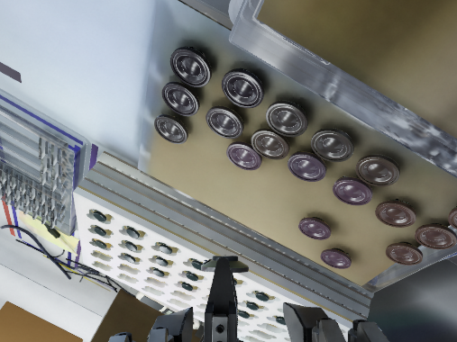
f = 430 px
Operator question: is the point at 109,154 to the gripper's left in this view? yes
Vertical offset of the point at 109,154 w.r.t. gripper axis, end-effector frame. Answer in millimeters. up by 103
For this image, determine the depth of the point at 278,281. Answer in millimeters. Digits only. 535
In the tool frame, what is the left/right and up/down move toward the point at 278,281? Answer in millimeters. right by 61 and down by 57
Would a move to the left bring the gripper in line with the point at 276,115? no
